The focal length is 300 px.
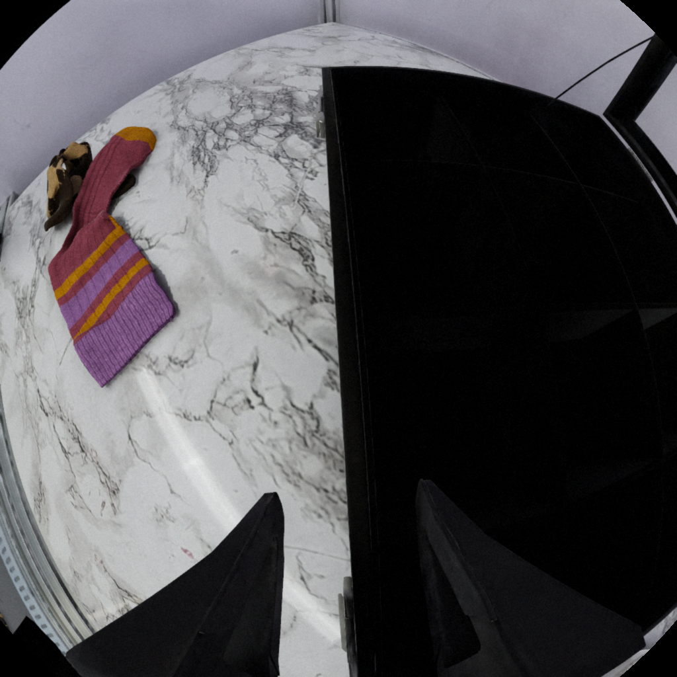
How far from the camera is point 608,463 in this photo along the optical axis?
0.374 feet

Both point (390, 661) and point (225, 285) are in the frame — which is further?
point (225, 285)

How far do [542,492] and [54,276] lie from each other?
0.361 meters

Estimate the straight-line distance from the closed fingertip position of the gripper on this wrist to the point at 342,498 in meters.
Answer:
0.059

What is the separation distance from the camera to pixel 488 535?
82 mm

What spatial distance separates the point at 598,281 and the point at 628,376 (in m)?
0.060

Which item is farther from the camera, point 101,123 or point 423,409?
point 101,123

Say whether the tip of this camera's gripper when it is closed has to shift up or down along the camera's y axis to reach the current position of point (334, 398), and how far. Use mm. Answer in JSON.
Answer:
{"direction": "up", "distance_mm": 22}

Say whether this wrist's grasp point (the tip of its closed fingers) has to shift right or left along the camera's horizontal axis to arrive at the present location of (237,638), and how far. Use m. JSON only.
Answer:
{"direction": "left", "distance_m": 0.032}

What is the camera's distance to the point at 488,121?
0.176 meters

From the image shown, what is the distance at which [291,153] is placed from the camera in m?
0.219

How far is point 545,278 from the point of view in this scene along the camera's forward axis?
0.170m

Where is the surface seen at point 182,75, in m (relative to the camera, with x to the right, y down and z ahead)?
(-0.255, -0.429, 0.315)

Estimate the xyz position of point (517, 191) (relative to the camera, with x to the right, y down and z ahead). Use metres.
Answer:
(0.108, -0.089, 0.146)

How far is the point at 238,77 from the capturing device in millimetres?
286

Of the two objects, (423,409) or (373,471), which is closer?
(373,471)

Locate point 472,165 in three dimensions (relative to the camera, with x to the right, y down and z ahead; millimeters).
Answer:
(72, -93, 134)

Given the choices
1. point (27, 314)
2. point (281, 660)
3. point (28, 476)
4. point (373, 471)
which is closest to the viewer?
point (373, 471)

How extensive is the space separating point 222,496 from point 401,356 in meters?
0.124

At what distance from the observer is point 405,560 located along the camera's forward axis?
0.405ft

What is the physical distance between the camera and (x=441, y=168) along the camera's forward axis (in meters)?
0.136

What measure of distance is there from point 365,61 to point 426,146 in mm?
231

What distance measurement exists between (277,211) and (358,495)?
0.615 feet

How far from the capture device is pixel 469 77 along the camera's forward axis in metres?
0.141

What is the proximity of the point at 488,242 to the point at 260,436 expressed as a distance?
6.22 inches

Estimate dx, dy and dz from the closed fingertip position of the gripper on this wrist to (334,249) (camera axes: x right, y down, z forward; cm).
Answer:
(-0.4, -8.3, 0.7)

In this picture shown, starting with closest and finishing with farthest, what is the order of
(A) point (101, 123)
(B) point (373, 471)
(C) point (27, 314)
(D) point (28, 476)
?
(B) point (373, 471) < (D) point (28, 476) < (C) point (27, 314) < (A) point (101, 123)
